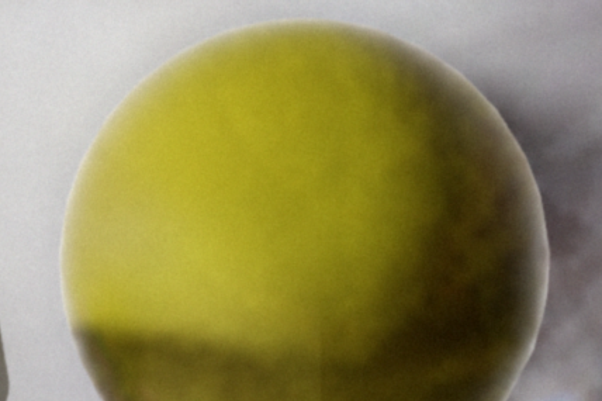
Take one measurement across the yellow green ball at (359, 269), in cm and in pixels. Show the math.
Physical span ≈ 5.4 cm
Edges: (63, 227), (546, 296)
Span in the image = √((546 − 63)² + (296 − 227)²) = 488 px
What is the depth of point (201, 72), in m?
0.09
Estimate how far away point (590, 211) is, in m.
0.14
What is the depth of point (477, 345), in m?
0.09
